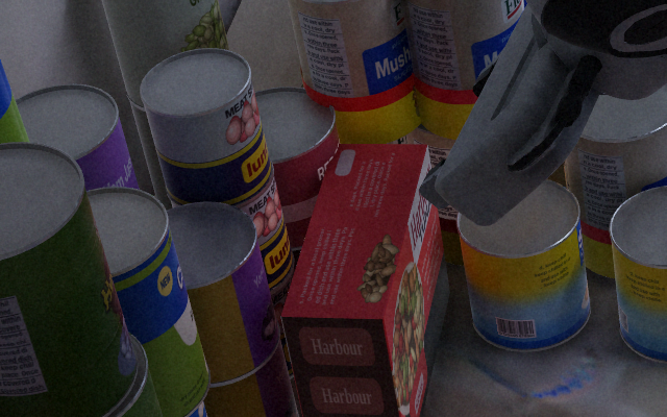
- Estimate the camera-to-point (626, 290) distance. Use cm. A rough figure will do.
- around 127 cm
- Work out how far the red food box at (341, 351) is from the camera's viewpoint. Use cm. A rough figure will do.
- around 120 cm
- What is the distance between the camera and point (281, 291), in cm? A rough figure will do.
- around 129 cm
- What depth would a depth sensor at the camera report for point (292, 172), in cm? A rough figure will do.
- around 128 cm
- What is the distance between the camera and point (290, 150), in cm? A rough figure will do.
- around 128 cm
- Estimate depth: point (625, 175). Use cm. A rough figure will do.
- around 130 cm
